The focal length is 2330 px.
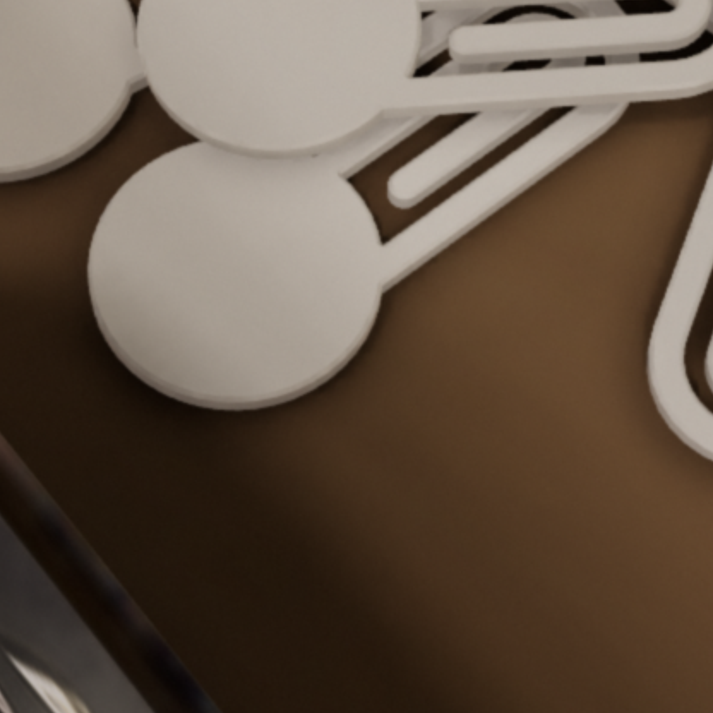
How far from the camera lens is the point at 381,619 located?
0.233 m

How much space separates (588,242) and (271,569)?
0.050 m

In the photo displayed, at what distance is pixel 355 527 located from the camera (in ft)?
0.777

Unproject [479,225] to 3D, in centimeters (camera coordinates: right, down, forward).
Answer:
(1.3, -1.4, 25.1)

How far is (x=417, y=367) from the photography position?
24.4 cm

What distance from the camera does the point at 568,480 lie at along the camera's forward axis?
23.9cm

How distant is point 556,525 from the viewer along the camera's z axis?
23.7cm

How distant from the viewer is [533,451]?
240 mm

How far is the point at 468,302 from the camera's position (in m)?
0.247

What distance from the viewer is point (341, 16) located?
0.827 feet

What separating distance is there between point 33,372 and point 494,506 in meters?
0.050

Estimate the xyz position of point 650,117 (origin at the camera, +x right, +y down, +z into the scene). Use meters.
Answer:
(0.033, -0.026, 0.257)

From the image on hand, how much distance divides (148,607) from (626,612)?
0.156ft

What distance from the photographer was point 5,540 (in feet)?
0.491

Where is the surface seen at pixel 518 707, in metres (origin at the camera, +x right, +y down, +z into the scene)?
(0.016, 0.034, 0.230)

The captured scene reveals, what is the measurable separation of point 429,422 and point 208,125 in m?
0.039

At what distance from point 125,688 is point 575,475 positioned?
0.334 feet
